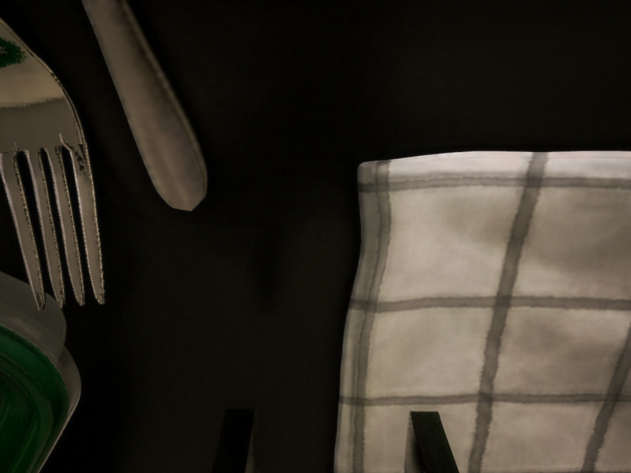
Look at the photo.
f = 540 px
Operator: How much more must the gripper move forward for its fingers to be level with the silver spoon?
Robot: 2 cm.
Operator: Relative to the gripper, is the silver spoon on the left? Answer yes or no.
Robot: yes
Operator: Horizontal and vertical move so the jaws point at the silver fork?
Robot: Shift it 7 cm to the left and 7 cm up.
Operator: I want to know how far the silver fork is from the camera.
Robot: I'd estimate 13 cm.
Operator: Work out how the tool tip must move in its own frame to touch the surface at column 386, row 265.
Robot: It needs 1 cm to the right, 4 cm up and 2 cm forward.
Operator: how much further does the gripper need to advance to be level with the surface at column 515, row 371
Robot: I'd say 3 cm.
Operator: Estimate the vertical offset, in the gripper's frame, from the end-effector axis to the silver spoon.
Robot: That's 7 cm up, gripper frame.
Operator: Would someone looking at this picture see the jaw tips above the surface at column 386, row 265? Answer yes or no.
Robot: No.
